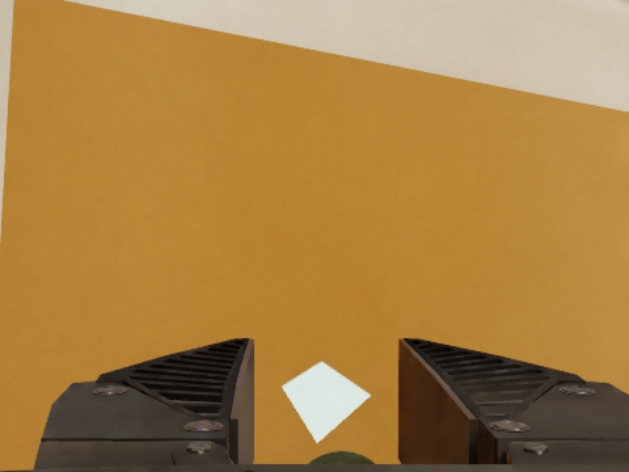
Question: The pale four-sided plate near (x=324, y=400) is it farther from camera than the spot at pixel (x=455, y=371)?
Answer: yes

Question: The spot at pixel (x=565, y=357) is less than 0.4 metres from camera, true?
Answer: yes

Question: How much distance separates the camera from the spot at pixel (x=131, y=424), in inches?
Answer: 4.2 inches

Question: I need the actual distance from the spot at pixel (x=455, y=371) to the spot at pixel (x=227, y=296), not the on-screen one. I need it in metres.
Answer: 0.065 metres

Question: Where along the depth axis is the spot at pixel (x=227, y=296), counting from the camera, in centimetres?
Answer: 18.8 centimetres

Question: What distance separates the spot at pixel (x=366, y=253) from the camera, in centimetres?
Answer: 18.9 centimetres

